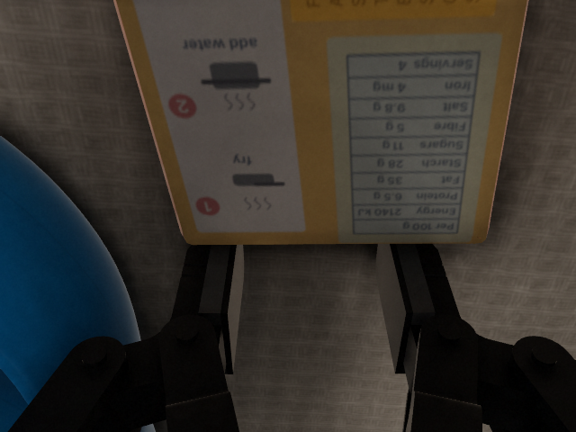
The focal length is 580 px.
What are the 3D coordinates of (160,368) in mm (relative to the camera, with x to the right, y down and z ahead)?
(-27, 32, 124)

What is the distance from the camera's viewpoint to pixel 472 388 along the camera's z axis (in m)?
0.11

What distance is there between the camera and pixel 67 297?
13.0 centimetres

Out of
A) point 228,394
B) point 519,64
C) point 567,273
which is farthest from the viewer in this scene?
point 567,273

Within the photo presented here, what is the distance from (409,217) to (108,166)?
0.08 metres

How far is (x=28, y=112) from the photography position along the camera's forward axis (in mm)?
146

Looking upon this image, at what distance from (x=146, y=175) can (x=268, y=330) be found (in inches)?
2.75

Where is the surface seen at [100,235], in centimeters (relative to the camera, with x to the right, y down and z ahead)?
(-5.5, 0.6, 17.0)

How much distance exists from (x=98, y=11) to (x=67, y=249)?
55mm

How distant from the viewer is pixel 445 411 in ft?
0.34

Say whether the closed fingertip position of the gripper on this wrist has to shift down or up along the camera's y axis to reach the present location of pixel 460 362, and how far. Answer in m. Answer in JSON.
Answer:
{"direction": "down", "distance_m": 0.019}

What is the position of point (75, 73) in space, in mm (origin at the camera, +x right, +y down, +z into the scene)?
(-51, -34, 140)

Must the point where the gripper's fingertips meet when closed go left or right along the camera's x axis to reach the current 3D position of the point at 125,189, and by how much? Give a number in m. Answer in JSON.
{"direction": "left", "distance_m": 0.051}

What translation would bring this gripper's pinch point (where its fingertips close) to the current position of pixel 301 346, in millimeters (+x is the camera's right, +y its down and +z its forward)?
(-2, 34, 38)

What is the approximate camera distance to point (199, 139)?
129 millimetres

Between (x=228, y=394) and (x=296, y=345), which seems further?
(x=296, y=345)

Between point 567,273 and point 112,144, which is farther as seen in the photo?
point 567,273

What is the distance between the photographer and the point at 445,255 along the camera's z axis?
175mm

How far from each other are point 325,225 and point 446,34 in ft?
0.17

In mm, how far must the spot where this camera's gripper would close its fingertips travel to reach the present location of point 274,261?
18

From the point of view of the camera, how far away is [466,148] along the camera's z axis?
13.1 centimetres

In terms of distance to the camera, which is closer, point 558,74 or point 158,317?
point 558,74

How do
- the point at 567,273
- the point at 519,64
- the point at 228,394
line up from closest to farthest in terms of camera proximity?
the point at 228,394 < the point at 519,64 < the point at 567,273

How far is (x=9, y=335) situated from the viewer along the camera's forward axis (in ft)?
0.39

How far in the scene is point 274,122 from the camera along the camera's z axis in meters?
0.13

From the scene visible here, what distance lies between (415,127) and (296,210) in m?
0.03

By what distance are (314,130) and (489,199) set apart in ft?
0.15
